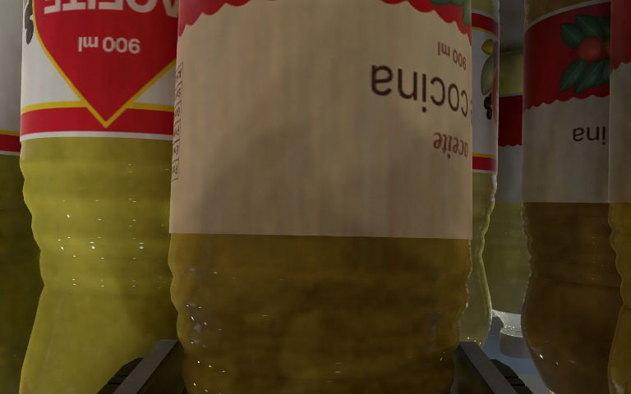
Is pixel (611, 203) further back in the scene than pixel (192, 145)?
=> Yes
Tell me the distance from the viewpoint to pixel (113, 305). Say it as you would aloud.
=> Fifteen centimetres
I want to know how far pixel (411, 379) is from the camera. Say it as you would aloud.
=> Eleven centimetres
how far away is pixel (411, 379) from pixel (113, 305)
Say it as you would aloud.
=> Nine centimetres
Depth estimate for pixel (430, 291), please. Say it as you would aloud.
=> Eleven centimetres
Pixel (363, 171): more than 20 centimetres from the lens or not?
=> No
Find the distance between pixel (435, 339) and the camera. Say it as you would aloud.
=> Eleven centimetres
